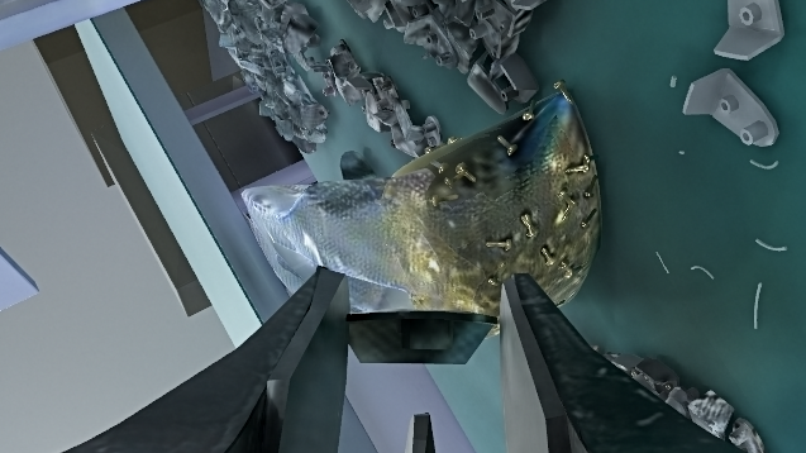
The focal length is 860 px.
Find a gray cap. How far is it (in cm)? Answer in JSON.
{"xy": [440, 47], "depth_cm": 39.3}
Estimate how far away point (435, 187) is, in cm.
33.5
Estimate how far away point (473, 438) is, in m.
0.732
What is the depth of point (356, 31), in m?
0.517
